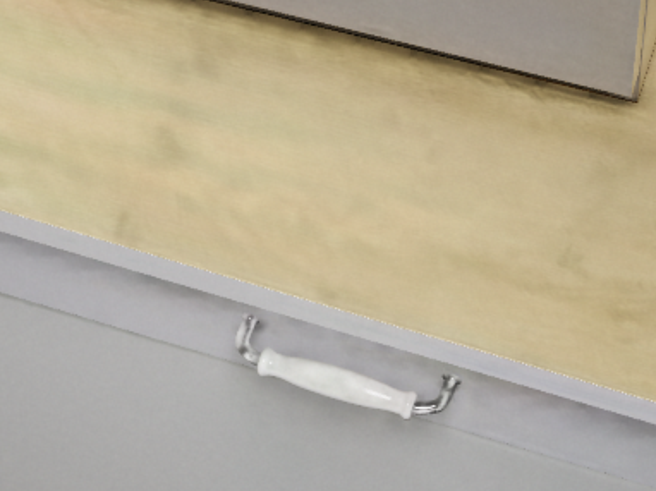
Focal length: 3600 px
**Is the camera more than 5 m away from the spot at (83, 133)? True or false?**
False.

**Tell me the distance from the viewpoint to the spot at (637, 55).**
I'd say 2.11 m.

**What's the distance to the spot at (133, 57) from the camera position?**
Roughly 2.21 m from the viewpoint.

**Compute the depth of the spot at (119, 66) in camera coordinates.**
2.21 m.

**What's the range from the camera to the spot at (188, 406)?**
The camera is 2.37 m from the spot at (188, 406).

**Estimate the distance from the camera to the spot at (364, 174).**
Estimated at 2.17 m.

**how far apart the spot at (119, 66) and the spot at (83, 133)**
I get 0.05 m.

